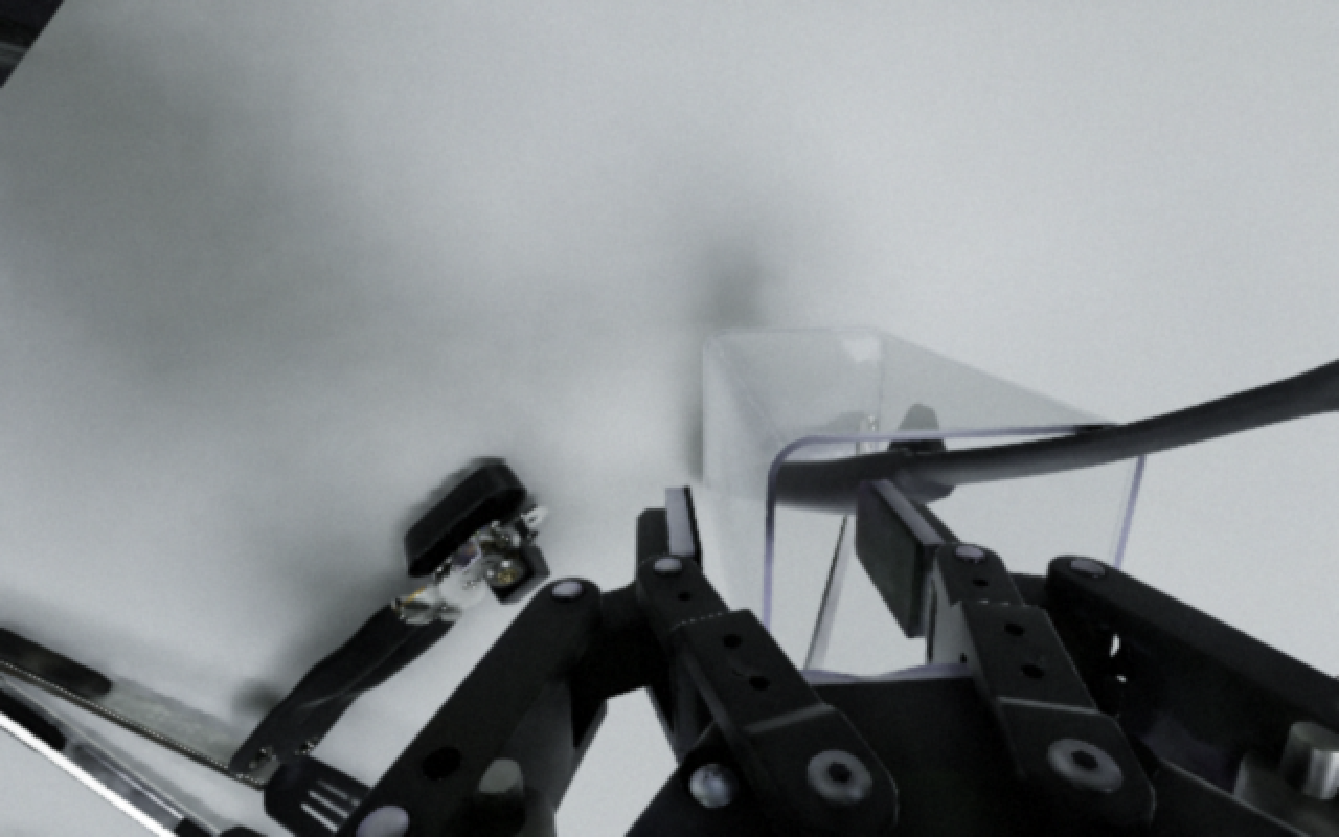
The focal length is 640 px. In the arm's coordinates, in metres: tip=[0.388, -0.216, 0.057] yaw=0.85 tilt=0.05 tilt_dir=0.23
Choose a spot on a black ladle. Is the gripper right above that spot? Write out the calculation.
Black ladle: at (927, 471)
Going straight down, the gripper lands at: (768, 513)
Offset right in the picture ≈ 0.061 m
Offset up in the picture ≈ -0.005 m, ignoring height (the point only appears above the landing spot because of the viewpoint)
Picture right, in the arm's axes = (cos(yaw), sin(yaw)) = (cos(0.85), sin(0.85)) = (0.660, 0.751)
Picture up, in the arm's axes = (-sin(yaw), cos(yaw)) = (-0.751, 0.660)
Move = offset right * picture right + offset up * picture up = 0.061 * (0.660, 0.751) + (-0.005) * (-0.751, 0.660) = (0.044, 0.043) m
Goal = tip + move = (0.388, -0.216) + (0.044, 0.043) = (0.432, -0.173) m
Length of the move = sqrt(0.044^2 + 0.043^2) = 0.062 m
Lined up (within 0.02 m)? 0.062 >= 0.02, so no
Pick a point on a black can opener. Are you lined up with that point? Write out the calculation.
Black can opener: at (396, 635)
Going straight down, the gripper lands at: (768, 513)
Offset right in the picture ≈ -0.154 m
Offset up in the picture ≈ -0.118 m
Picture right, in the arm's axes = (cos(yaw), sin(yaw)) = (cos(0.85), sin(0.85)) = (0.660, 0.751)
Picture up, in the arm's axes = (-sin(yaw), cos(yaw)) = (-0.751, 0.660)
Move = offset right * picture right + offset up * picture up = -0.154 * (0.660, 0.751) + (-0.118) * (-0.751, 0.660) = (-0.013, -0.194) m
Goal = tip + move = (0.388, -0.216) + (-0.013, -0.194) = (0.375, -0.410) m
Length of the move = sqrt((-0.013)^2 + (-0.194)^2) = 0.194 m
Lined up (within 0.02 m)? 0.194 >= 0.02, so no
